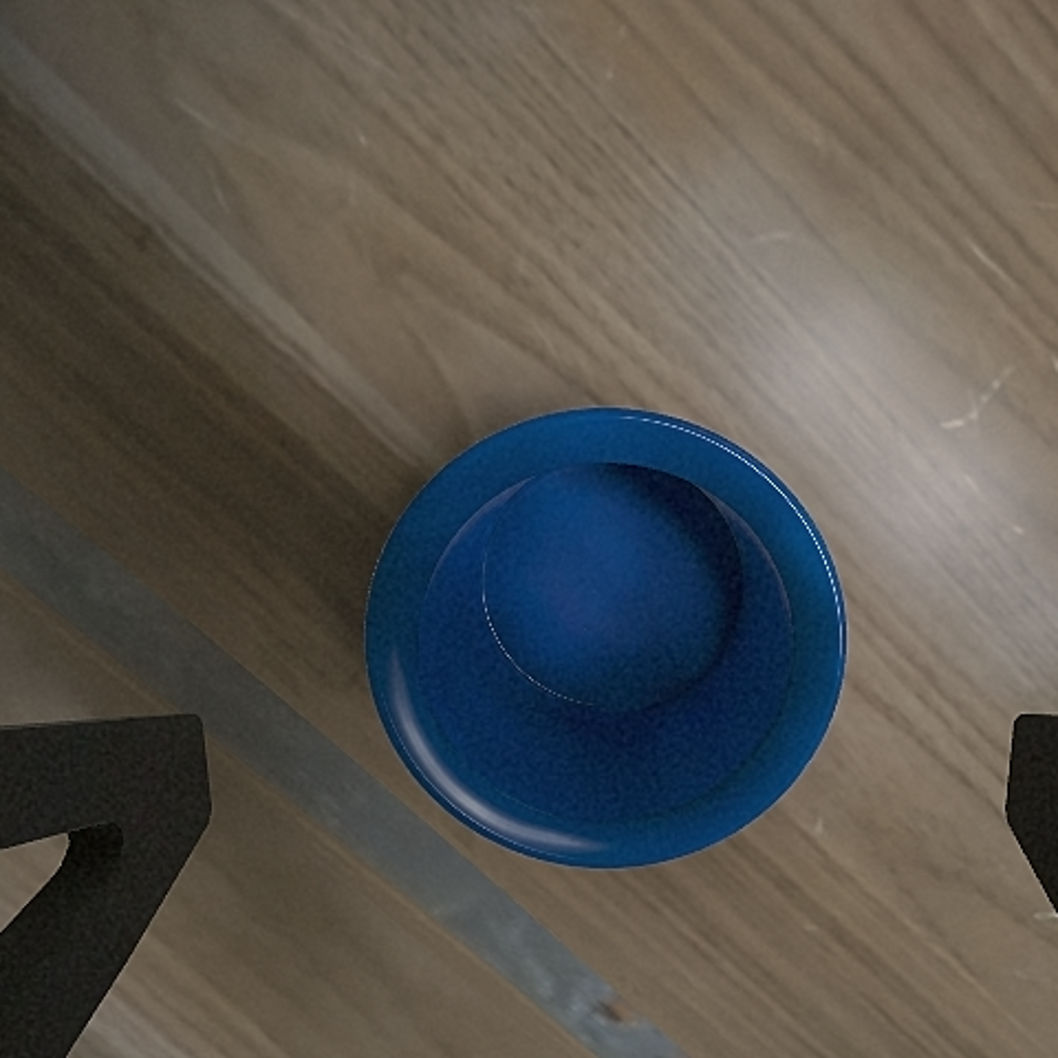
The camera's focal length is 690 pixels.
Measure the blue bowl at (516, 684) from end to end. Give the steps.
Real size ~ 8.1 cm
Endpoints: (363, 638), (846, 638)
Size in the image = 846 - 363 = 483 px
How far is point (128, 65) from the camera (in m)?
0.142
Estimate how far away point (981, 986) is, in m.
0.182
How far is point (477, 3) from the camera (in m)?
0.140
